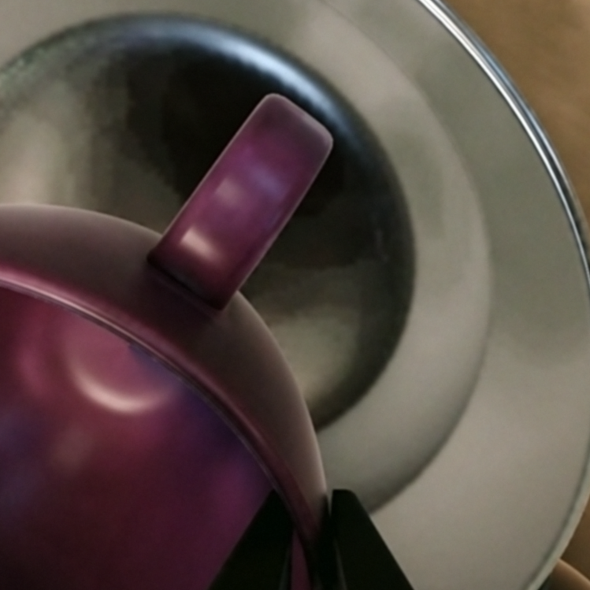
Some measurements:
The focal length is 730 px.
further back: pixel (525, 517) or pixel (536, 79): Pixel (536, 79).
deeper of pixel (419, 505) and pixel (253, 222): Pixel (419, 505).
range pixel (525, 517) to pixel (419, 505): 4 centimeters.
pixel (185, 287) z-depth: 10 centimeters.
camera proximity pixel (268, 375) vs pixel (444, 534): Pixel (268, 375).
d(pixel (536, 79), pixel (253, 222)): 10 centimeters.
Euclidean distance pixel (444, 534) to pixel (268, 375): 8 centimeters.
